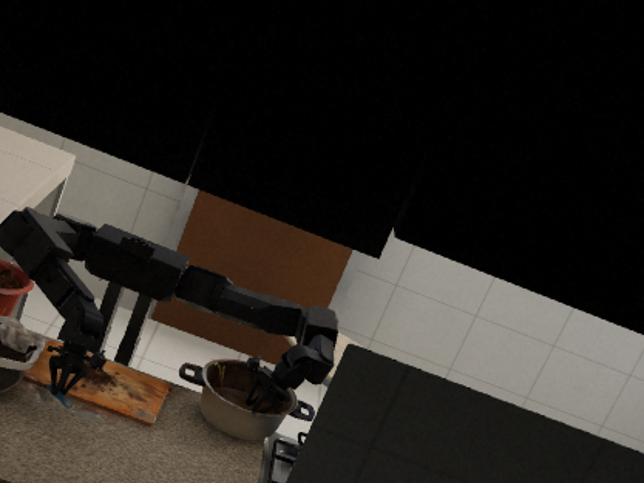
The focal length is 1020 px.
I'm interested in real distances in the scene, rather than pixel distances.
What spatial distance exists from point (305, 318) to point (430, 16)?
1199 millimetres

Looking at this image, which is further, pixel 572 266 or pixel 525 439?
pixel 525 439

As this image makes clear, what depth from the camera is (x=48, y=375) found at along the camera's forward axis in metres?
2.458

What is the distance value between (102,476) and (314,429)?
49.9 cm

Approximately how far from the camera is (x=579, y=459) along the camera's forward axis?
2.039 m

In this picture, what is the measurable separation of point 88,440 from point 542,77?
1.283 m

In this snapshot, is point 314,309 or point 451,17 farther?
point 314,309

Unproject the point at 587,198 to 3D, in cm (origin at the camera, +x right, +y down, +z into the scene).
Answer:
(48.5, -7.9, 183.8)

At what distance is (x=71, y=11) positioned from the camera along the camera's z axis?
5.795ft

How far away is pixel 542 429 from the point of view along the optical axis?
6.631ft

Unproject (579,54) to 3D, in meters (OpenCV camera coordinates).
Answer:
(0.449, -0.326, 1.757)

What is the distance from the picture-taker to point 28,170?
12.003 ft

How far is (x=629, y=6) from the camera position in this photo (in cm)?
172.8

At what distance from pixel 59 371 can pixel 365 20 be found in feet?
4.077

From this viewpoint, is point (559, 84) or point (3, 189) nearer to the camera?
point (559, 84)

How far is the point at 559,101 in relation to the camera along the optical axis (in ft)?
5.853

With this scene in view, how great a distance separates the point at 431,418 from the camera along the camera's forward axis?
6.632 feet

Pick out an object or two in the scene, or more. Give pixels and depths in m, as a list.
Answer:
- wooden cutting board [130,394]: 2.521 m
